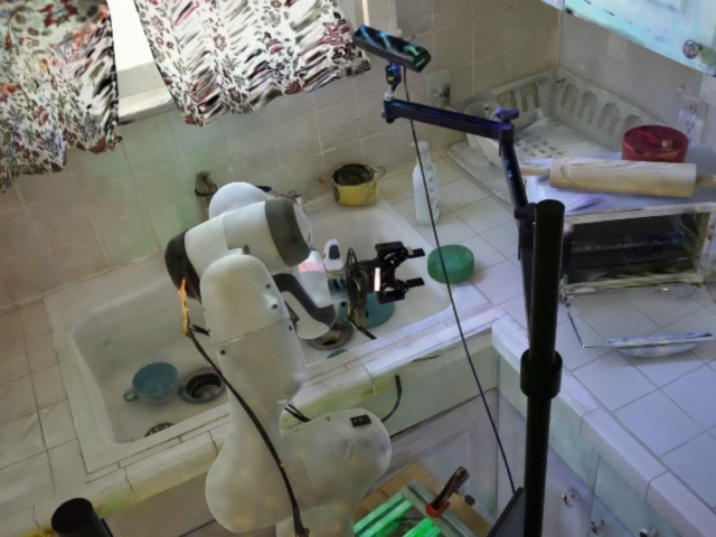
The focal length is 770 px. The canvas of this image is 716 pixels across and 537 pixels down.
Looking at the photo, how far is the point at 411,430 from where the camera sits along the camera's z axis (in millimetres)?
1618

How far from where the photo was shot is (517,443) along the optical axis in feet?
5.54

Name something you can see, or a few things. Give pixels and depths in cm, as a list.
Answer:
- rolling pin (653,184): 144.2 cm
- teal container (163,382): 177.7 cm

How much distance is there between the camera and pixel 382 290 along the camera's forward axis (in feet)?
5.38

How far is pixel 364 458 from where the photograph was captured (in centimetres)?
100.8

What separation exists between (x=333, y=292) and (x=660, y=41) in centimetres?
75.6

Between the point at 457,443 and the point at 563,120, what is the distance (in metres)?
0.93

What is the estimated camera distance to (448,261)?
1.64 m

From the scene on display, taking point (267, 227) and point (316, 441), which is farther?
point (267, 227)

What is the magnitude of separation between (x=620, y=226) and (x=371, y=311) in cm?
59.7

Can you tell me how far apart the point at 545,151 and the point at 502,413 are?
2.297 feet

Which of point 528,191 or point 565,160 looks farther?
point 528,191

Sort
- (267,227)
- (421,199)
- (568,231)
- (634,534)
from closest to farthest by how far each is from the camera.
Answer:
1. (267,227)
2. (634,534)
3. (568,231)
4. (421,199)

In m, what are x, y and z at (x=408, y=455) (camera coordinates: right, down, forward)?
(0.108, 0.399, 1.641)

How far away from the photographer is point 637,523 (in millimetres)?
1338

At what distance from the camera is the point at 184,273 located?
1069 millimetres

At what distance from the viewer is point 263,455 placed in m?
0.98

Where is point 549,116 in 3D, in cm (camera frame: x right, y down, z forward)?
(52.5, -41.5, 210.8)
